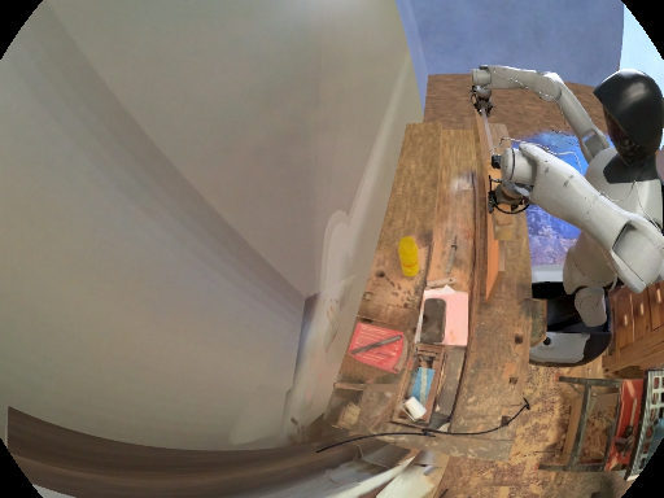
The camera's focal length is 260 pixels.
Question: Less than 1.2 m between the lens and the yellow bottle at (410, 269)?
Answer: Yes.

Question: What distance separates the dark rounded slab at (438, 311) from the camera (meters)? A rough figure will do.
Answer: 0.89 m.

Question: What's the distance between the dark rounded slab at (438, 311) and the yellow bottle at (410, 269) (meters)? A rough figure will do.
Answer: 0.19 m.

